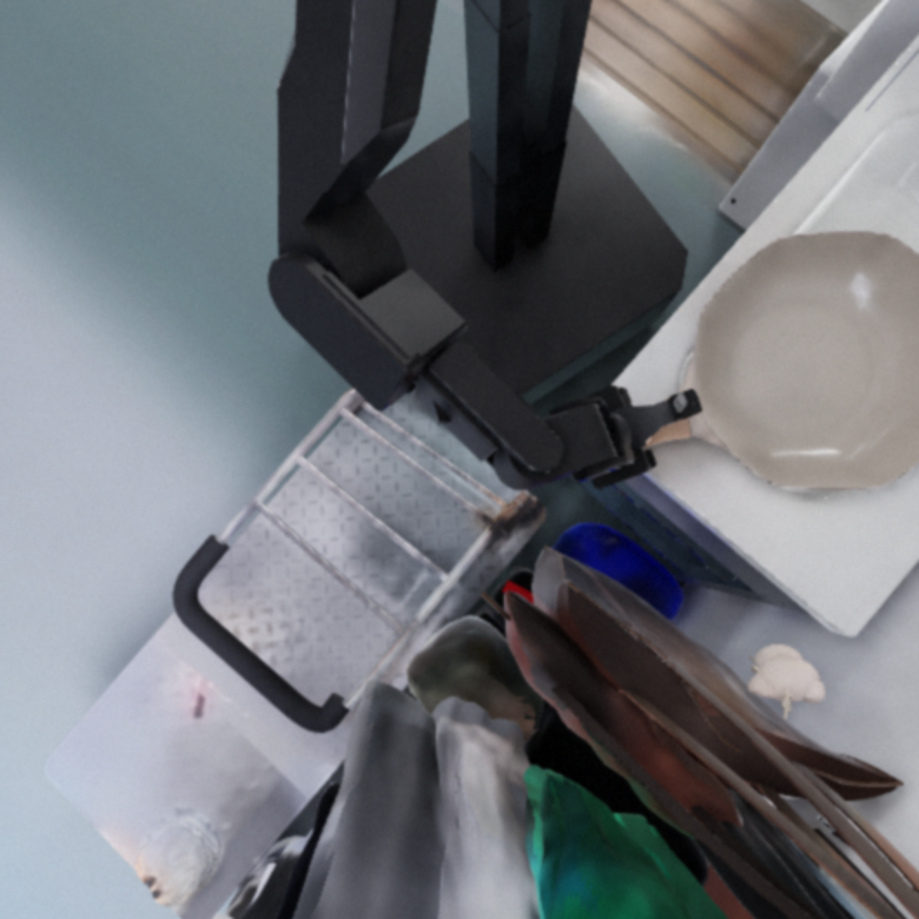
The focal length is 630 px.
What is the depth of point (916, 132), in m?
0.856
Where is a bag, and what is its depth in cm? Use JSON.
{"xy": [669, 782], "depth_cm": 54.7}
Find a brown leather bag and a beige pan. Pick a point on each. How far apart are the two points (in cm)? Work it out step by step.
Brown leather bag: at (678, 690), depth: about 56.5 cm
Beige pan: at (836, 407), depth: about 81.5 cm
Difference in the image plane: about 40.0 cm
Depth difference = 81.5 - 56.5 = 25.0 cm
Straight-line distance = sqrt(difference in the image plane^2 + depth difference^2) = sqrt(40.0^2 + 25.0^2) = 47.2 cm
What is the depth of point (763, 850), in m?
0.507
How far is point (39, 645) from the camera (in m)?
1.610
